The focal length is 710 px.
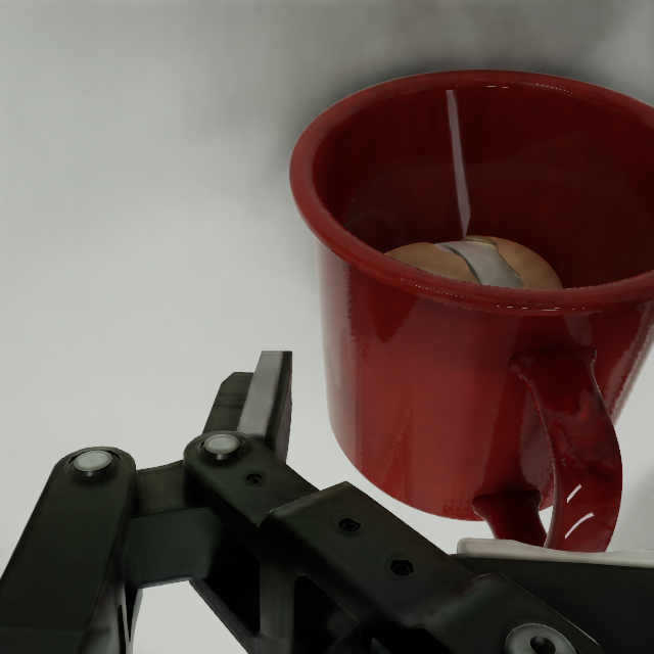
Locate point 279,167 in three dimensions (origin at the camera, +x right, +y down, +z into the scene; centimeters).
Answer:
(-1.4, -4.6, 20.4)

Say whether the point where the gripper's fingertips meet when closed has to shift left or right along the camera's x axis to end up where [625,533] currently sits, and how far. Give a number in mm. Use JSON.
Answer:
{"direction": "right", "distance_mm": 86}

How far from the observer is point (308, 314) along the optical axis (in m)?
0.238

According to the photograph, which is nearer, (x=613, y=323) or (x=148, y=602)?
(x=613, y=323)

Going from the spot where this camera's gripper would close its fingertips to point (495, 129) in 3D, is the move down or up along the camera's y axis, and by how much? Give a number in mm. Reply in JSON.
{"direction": "up", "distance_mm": 65}

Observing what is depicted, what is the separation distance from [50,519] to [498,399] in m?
0.087

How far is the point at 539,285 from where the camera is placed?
187 millimetres

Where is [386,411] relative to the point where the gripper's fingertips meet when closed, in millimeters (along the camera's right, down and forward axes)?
(-23, 7, -8)

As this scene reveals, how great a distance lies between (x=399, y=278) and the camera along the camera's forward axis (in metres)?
0.124

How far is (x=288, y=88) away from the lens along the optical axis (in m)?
0.190

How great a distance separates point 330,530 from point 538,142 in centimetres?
13.7

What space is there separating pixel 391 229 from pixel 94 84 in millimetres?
90

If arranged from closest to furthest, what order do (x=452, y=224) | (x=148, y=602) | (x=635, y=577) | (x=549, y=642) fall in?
1. (x=549, y=642)
2. (x=635, y=577)
3. (x=452, y=224)
4. (x=148, y=602)

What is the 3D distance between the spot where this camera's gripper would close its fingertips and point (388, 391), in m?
0.027

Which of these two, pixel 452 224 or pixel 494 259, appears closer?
pixel 494 259

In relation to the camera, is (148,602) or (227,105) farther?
(148,602)

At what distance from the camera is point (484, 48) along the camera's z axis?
180 mm

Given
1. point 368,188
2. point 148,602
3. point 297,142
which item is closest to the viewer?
point 297,142

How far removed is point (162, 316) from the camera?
24.2 centimetres

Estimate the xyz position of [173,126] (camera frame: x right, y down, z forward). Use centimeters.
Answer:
(-4.3, -5.6, 19.8)

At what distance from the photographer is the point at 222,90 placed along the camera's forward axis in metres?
0.191

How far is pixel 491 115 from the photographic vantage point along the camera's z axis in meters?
0.186

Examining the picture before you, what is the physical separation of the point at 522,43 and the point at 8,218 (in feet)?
0.519

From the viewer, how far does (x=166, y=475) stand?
0.366ft

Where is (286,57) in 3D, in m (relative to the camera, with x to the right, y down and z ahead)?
(-0.010, -0.070, 0.184)

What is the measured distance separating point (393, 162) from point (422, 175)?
0.011 meters

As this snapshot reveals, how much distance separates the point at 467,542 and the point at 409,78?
0.124m
